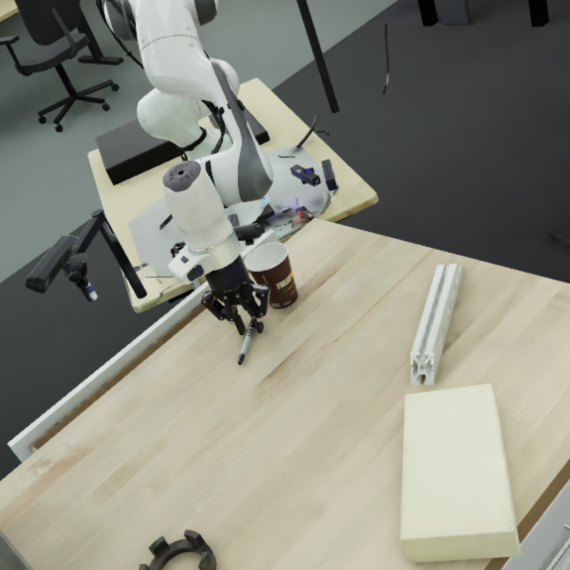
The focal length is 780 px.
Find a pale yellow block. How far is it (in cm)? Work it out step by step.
Position in the image: (462, 490)
Edges: (402, 483), (507, 469)
Span in pixels = sqrt((507 - 402)^2 + (483 - 469)^2) = 106 px
Physical span ≈ 13.7 cm
Distance from the camera = focal length * physical span / span in pixels = 780 * 13.7 / 106 = 100.8 cm
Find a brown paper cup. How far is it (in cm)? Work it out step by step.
Position in the image: (266, 263)
Edges: (261, 245), (290, 305)
Span in pixels = sqrt((290 - 261)^2 + (305 - 245)^2) = 67 px
Physical span ≈ 12.9 cm
Distance from the camera = focal length * physical span / span in pixels = 780 * 12.9 / 67 = 150.2 cm
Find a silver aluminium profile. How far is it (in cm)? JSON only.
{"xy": [421, 349], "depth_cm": 127.6}
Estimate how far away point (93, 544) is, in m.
1.218
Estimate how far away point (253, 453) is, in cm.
125.8
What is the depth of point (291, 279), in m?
1.515
